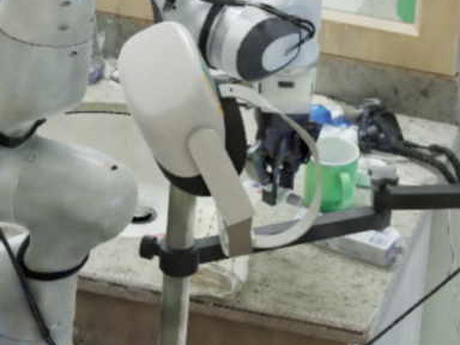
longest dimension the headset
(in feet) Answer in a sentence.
It measures roughly 0.9 feet.
